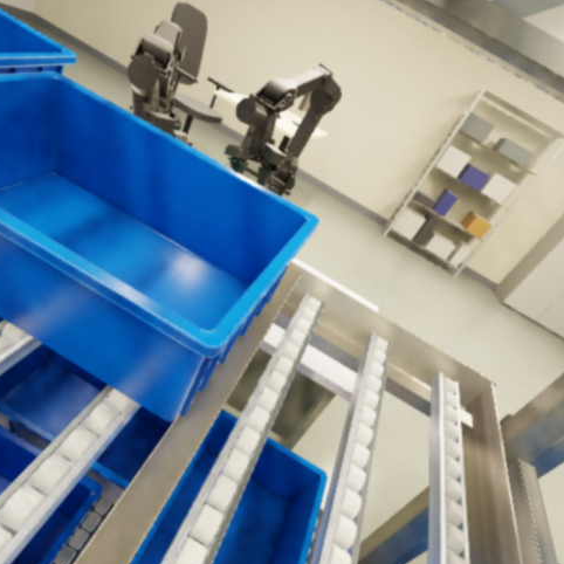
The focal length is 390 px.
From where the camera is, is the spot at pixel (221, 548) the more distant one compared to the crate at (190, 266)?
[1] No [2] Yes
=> 2
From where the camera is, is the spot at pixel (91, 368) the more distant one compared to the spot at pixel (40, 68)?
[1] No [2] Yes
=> 1
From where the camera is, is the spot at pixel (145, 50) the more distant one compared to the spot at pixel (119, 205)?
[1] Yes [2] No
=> 1
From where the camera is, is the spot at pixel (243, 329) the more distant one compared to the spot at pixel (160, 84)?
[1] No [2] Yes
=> 1
